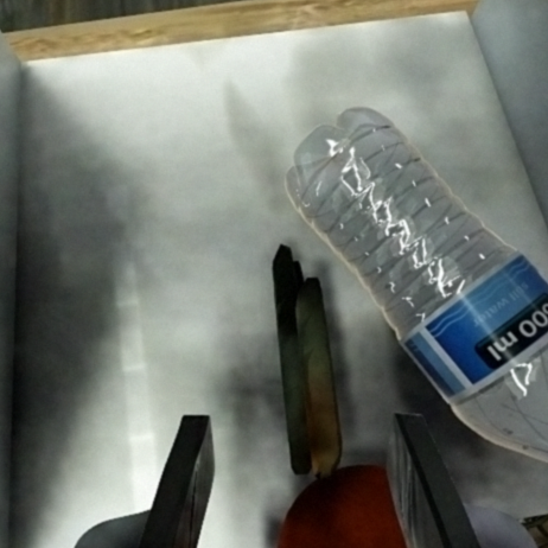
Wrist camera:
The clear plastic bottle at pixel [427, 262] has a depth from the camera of 7.7 inches.
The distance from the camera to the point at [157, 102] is 11.6 inches.
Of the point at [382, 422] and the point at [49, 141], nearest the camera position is the point at [382, 422].
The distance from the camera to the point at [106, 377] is 9.4 inches.
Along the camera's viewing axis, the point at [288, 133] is 11.3 inches out.
